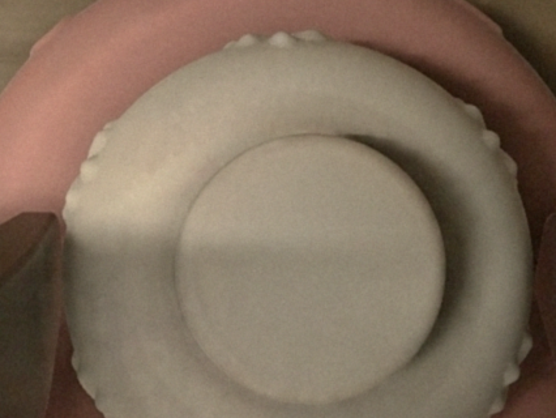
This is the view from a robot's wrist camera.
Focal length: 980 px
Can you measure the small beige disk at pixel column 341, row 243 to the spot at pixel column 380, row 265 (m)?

0.004 m

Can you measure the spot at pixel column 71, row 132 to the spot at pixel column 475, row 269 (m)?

0.051 m

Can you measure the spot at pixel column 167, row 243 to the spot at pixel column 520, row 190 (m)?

0.047 m

